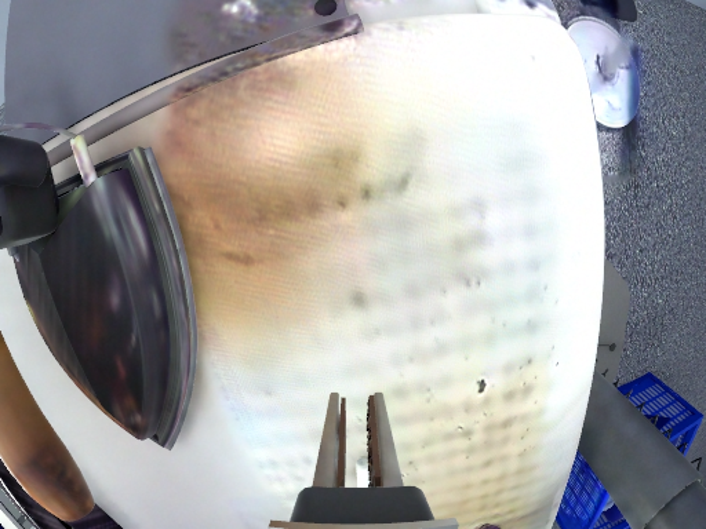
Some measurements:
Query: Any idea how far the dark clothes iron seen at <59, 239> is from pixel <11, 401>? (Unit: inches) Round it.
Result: 4 in
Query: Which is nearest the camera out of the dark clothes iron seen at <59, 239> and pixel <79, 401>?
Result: the dark clothes iron seen at <59, 239>
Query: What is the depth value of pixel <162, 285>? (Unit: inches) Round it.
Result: 8 in
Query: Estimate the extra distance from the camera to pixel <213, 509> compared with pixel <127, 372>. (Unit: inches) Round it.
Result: 4 in
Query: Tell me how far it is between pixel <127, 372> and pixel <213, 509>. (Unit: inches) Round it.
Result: 8 in
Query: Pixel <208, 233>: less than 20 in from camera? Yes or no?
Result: yes
